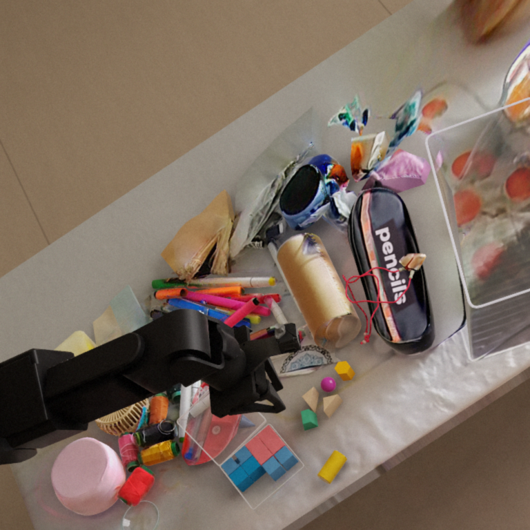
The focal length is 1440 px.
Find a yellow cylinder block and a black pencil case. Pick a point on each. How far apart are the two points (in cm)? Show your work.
Yellow cylinder block: at (332, 463), depth ≈ 178.5 cm
Black pencil case: at (387, 214), depth ≈ 191.4 cm
Offset across the image ≈ 32.2 cm
Depth offset = 191.4 - 178.5 = 12.9 cm
Total distance = sqrt(offset across the image^2 + depth offset^2) = sqrt(32.2^2 + 12.9^2) = 34.7 cm
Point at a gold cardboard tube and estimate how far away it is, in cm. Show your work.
Position in the image: (334, 316)
Edge pixels: (291, 236), (344, 345)
Apparent size = sqrt((344 - 291)^2 + (345 - 236)^2) = 121 px
Physical size ≈ 16.6 cm
Distance = focal length * physical size / apparent size = 1440 * 16.6 / 121 = 197.6 cm
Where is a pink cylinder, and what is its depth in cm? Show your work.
Position in the image: (81, 483)
Edge pixels: (71, 510), (104, 443)
Apparent size = sqrt((104 - 71)^2 + (510 - 443)^2) = 75 px
Physical size ≈ 9.7 cm
Distance = focal length * physical size / apparent size = 1440 * 9.7 / 75 = 186.2 cm
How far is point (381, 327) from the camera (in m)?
1.826
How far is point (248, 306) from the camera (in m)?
1.952
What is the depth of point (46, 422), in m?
1.735
